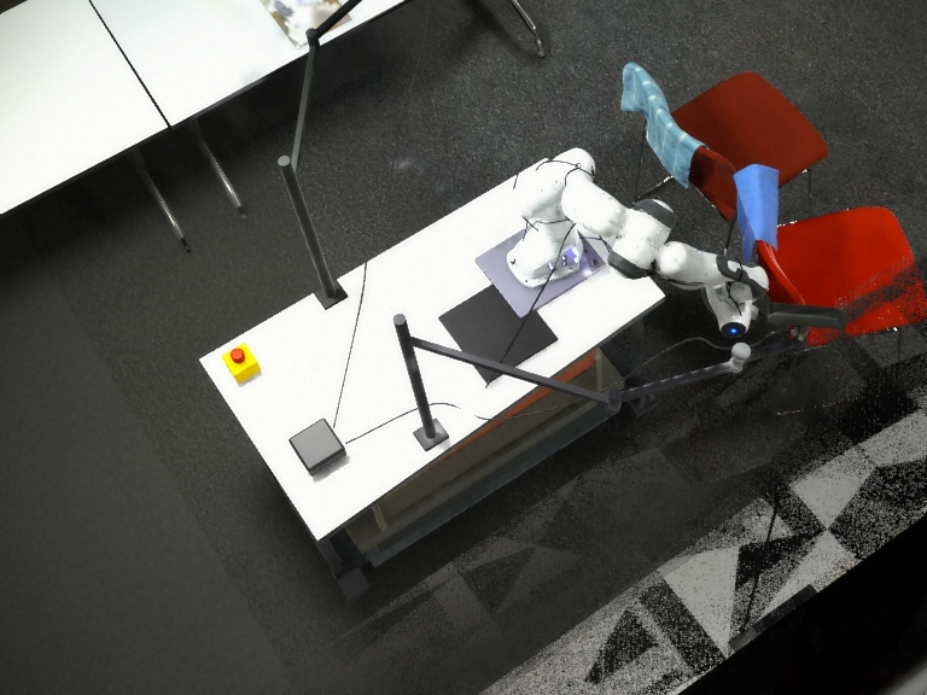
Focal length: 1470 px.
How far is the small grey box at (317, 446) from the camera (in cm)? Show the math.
True span ≈ 12.0 cm
Endpoints: (299, 458), (336, 435)
Span in the image = √((336 - 299)² + (458 - 435)²) = 44 px
Depth = focal length × true span / span in the image = 1470 × 12.0 / 44 = 400.9 cm
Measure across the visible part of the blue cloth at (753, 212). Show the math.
True span ≈ 12.9 cm
Endpoints: (737, 215), (777, 210)
Span in the image = √((777 - 737)² + (215 - 210)²) = 40 px
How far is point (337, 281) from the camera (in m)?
4.302
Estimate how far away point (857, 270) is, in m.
4.525
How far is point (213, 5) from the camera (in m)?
4.871
